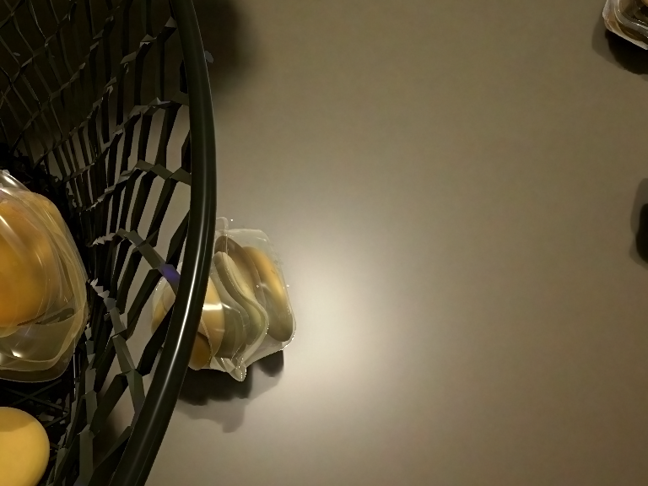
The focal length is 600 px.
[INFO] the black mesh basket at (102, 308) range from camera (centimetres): 9
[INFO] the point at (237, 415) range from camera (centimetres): 16
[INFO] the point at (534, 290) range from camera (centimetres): 19
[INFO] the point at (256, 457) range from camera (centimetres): 15
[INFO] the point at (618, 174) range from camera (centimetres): 22
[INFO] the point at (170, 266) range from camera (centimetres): 6
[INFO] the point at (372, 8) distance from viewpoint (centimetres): 24
